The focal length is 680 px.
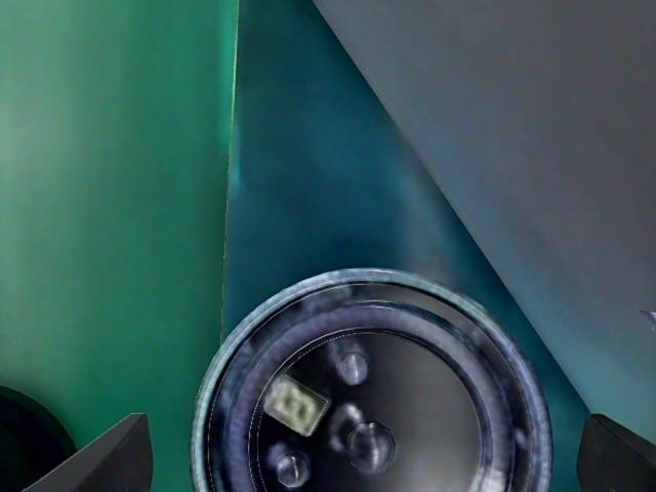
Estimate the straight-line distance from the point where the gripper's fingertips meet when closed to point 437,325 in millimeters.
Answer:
26

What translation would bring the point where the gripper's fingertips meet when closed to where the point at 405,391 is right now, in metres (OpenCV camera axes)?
(0.008, -0.008, 0.004)

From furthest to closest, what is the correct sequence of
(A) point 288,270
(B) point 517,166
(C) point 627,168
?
(A) point 288,270, (B) point 517,166, (C) point 627,168

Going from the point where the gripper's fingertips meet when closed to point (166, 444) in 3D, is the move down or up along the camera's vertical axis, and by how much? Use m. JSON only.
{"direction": "down", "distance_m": 0.023}

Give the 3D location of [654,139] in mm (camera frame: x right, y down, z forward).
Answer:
(39, -13, 81)

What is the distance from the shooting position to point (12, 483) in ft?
0.573

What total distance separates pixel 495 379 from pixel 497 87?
0.188ft

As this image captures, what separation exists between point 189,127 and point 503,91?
122mm

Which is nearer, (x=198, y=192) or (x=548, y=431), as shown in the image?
(x=548, y=431)

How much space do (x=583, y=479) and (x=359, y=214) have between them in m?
0.102

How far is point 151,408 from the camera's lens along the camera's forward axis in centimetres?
21.0

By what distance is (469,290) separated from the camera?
206 millimetres

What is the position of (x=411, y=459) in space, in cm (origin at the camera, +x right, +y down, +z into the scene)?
(1.7, 4.3, 13.7)

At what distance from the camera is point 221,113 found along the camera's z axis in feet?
0.695

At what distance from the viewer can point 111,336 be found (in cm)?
21.0

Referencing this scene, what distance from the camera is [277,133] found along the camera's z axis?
20.8 cm

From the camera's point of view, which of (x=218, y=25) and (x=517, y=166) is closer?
(x=517, y=166)

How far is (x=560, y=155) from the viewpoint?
10.9 cm

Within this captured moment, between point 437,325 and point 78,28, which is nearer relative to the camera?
point 437,325

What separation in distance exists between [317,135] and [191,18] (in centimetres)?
5.5

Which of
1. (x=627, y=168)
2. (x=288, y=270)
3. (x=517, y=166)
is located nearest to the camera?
(x=627, y=168)

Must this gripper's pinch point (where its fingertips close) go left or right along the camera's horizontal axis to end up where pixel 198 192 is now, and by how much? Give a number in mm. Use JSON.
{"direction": "left", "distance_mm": 48}

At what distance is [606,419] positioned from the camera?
0.409 ft

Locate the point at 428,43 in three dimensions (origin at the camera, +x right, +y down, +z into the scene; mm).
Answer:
(20, -40, 134)

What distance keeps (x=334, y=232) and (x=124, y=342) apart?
73 millimetres

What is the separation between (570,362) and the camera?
190 mm

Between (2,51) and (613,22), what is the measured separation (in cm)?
19.5
